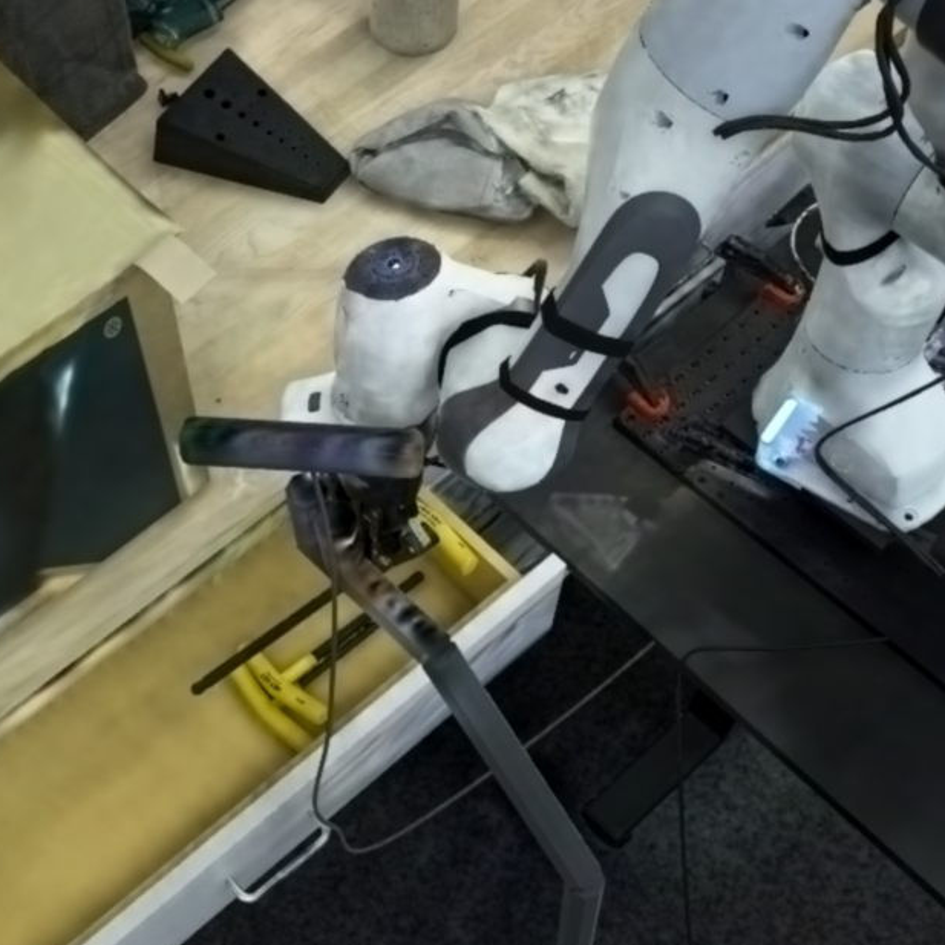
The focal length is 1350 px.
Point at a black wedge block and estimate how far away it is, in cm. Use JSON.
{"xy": [251, 115], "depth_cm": 145.5}
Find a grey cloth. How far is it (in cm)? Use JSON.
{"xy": [431, 169], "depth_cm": 140.9}
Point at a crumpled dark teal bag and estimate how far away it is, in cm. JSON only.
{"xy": [192, 16], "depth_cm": 154.3}
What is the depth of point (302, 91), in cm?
151.5
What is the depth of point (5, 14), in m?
1.307
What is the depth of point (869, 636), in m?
1.322
